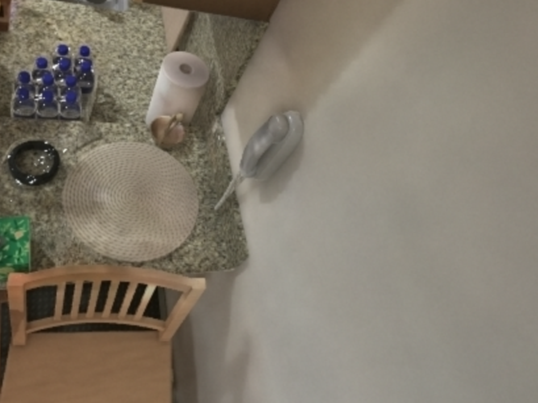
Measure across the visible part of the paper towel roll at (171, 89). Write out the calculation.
True size ~ 15.0 cm
Opposite edges: (155, 84), (200, 98)
Size in pixels = sqrt((200 - 155)**2 + (98 - 84)**2) = 47 px
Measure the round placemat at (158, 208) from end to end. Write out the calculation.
True size ~ 30.5 cm
Opposite edges: (90, 192), (197, 218)
Size in pixels = sqrt((197 - 90)**2 + (218 - 192)**2) = 110 px
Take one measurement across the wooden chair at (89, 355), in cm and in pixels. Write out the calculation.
True size ~ 45.6 cm
Opposite edges: (9, 348), (172, 363)
Size in pixels = sqrt((172 - 9)**2 + (363 - 348)**2) = 164 px
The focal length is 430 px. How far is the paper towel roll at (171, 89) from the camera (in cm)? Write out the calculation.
Depth = focal length * true size / size in pixels = 430 * 15.0 / 47 = 137.2 cm
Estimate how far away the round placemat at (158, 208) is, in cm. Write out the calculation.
Depth = focal length * true size / size in pixels = 430 * 30.5 / 110 = 119.2 cm
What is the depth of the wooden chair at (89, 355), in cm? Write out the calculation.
Depth = focal length * true size / size in pixels = 430 * 45.6 / 164 = 119.6 cm
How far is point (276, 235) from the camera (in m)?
0.983
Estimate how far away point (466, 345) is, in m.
0.528
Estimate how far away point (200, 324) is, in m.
1.471
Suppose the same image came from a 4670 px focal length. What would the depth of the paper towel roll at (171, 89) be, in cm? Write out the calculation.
Depth = focal length * true size / size in pixels = 4670 * 15.0 / 47 = 1490.4 cm
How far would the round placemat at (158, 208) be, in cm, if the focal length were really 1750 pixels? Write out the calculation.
Depth = focal length * true size / size in pixels = 1750 * 30.5 / 110 = 485.2 cm
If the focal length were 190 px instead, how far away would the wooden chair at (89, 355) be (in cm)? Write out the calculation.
Depth = focal length * true size / size in pixels = 190 * 45.6 / 164 = 52.8 cm
